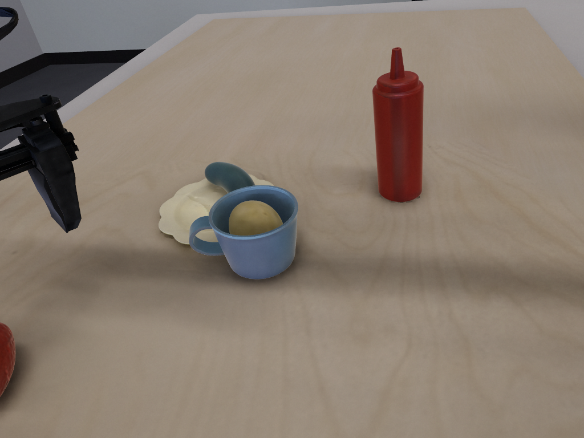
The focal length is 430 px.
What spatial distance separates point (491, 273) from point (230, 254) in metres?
0.162

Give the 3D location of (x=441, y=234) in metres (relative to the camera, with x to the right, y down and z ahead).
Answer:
(0.103, 0.011, 0.298)

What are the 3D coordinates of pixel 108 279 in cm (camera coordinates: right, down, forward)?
(-12.7, 4.2, 29.6)

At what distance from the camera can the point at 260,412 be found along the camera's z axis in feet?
0.680

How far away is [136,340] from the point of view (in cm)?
25.0

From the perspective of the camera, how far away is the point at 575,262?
264mm

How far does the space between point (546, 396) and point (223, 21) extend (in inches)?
37.04

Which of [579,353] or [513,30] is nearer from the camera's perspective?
[579,353]

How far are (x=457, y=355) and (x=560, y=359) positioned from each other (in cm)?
4.9

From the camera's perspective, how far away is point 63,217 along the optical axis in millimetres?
224

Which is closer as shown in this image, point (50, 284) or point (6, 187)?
point (50, 284)

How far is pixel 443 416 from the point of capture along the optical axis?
196 millimetres

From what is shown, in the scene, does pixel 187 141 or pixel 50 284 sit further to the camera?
pixel 187 141

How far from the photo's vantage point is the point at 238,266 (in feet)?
0.897

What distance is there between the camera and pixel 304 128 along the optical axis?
1.503 ft

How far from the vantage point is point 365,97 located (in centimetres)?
51.0

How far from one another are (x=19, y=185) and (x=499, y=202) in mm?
435

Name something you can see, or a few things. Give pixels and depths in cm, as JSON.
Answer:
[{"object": "teal cucumber", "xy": [225, 170], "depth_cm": 34.3}, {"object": "blue cup", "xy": [272, 251], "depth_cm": 26.3}, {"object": "red squeeze bottle", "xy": [404, 130], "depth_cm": 29.5}]
